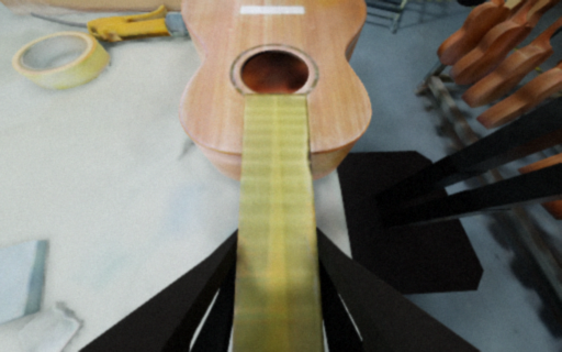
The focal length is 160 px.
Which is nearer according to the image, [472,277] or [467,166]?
[467,166]

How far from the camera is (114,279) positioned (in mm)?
134

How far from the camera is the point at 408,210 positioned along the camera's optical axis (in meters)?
0.551

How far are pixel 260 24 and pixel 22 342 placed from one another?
31.9cm

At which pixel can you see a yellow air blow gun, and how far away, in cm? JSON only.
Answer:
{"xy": [133, 25], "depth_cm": 24.9}

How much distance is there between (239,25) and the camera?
0.165 m

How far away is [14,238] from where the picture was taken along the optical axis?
0.476 feet

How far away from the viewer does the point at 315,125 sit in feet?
0.394

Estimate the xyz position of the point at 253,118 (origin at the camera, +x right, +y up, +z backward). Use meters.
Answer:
(-0.020, 0.041, -0.117)

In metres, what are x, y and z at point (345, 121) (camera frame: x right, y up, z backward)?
(0.048, 0.041, -0.122)

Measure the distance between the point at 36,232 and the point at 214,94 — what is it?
0.205m

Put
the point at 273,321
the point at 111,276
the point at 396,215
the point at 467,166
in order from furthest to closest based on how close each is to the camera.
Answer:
the point at 396,215 > the point at 467,166 > the point at 111,276 > the point at 273,321

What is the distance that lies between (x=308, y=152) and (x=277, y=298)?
0.082 meters

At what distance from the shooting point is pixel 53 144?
0.185 meters

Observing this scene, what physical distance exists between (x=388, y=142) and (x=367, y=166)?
1.766 ft

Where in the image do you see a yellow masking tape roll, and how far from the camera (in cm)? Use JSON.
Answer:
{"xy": [31, 58], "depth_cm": 22.1}

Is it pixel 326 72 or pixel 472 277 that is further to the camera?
pixel 472 277

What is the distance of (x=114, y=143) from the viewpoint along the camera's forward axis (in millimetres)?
187

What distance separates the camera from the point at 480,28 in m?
0.867
